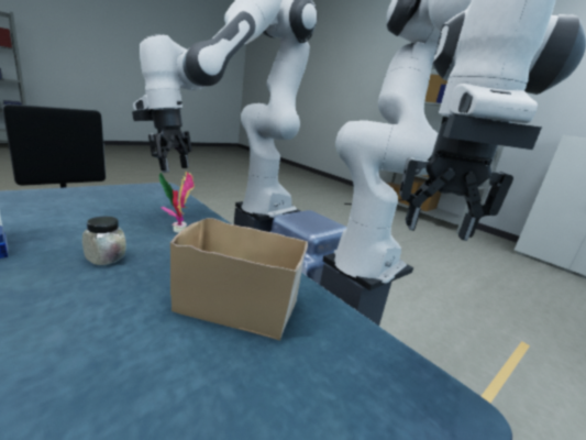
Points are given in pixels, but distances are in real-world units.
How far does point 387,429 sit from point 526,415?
1.467m

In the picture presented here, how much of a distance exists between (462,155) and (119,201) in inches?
43.78

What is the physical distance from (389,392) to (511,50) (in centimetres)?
50.4

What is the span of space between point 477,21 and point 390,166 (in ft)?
1.310

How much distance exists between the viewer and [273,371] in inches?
20.66

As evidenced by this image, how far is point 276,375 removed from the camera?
51.7cm

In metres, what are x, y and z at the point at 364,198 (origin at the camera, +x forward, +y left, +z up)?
(0.797, -0.176, 0.053)

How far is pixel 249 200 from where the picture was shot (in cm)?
118.9

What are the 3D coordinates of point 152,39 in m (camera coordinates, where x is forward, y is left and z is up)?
(0.774, 0.349, 0.447)

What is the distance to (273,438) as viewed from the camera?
16.57 inches

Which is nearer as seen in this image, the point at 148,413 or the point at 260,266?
the point at 148,413

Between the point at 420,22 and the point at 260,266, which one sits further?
the point at 420,22

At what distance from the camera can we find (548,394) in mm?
1602

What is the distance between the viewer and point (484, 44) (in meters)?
0.379

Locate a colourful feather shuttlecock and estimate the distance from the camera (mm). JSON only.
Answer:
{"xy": [187, 188], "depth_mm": 909}

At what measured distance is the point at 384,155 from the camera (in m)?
0.751

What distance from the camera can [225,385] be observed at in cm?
48.5

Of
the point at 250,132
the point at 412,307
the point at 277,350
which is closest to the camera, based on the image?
the point at 277,350

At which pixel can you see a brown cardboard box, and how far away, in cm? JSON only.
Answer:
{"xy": [214, 250], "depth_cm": 70.0}
